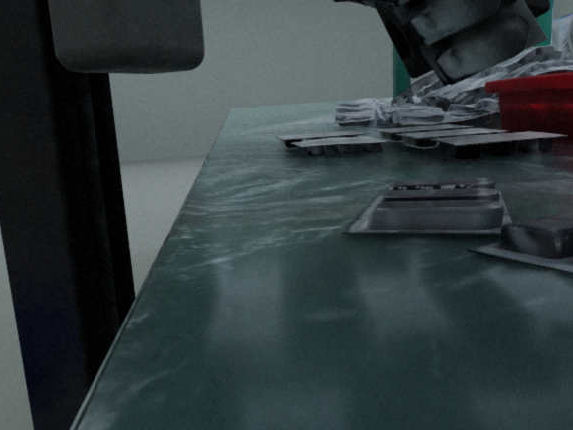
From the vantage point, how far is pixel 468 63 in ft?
1.20

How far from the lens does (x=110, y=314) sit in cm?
69.2

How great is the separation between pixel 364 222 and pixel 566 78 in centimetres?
32.7

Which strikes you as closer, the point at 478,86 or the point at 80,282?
the point at 80,282

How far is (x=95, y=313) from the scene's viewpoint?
0.66m

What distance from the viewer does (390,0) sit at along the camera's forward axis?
1.011 ft

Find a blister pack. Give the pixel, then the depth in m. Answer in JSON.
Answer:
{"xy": [469, 213], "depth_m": 0.224}

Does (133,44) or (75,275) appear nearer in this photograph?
(133,44)

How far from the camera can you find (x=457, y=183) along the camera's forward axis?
0.924 feet

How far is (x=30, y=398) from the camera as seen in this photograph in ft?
2.32

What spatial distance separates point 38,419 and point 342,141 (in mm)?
516

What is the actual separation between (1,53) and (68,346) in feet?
1.11

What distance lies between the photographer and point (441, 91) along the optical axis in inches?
32.18

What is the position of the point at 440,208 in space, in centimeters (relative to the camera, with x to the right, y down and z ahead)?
(6.1, -0.3, 22.8)

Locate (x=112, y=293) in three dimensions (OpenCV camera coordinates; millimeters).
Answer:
(-210, 94, 689)

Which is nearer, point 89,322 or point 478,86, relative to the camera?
point 89,322

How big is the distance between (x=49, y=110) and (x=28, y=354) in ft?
0.98

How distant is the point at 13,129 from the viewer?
0.63 m
